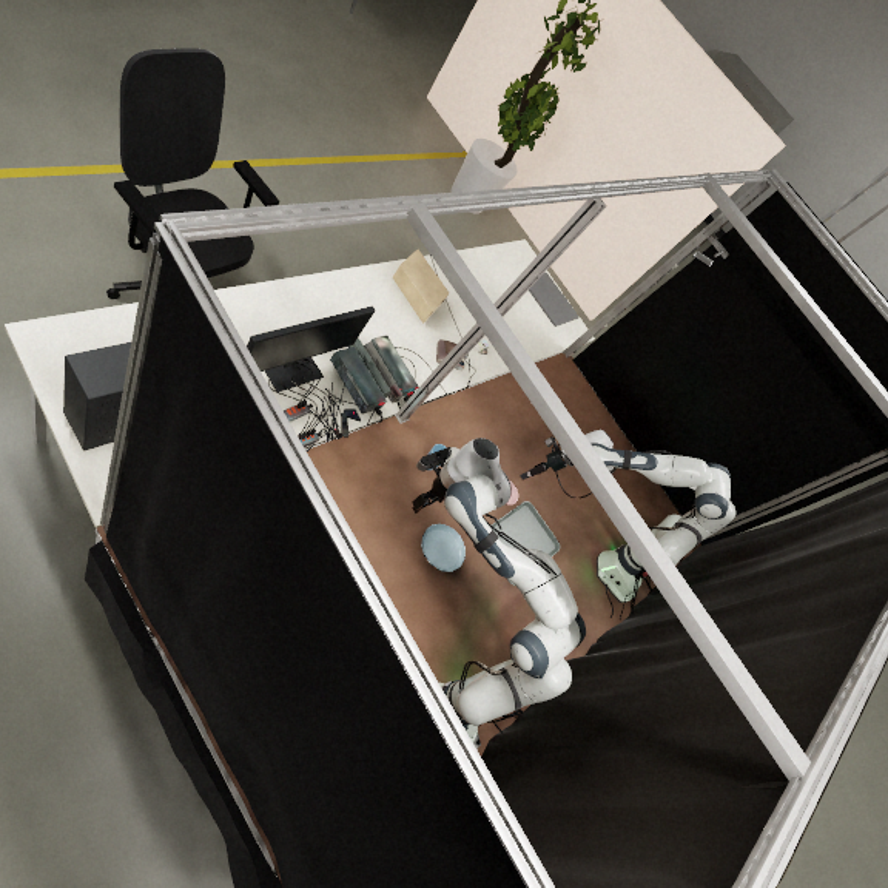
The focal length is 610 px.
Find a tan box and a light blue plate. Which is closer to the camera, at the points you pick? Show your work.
Tan box: at (417, 285), depth: about 280.3 cm
Light blue plate: at (450, 551), depth: about 230.8 cm
Compare the depths: 230.8 < 280.3
Answer: light blue plate
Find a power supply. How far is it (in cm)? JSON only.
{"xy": [400, 372], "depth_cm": 255.3}
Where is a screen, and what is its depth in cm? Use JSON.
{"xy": [324, 333], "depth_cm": 221.8}
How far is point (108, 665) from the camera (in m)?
2.260
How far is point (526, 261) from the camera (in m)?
3.493
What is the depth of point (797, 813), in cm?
90.9
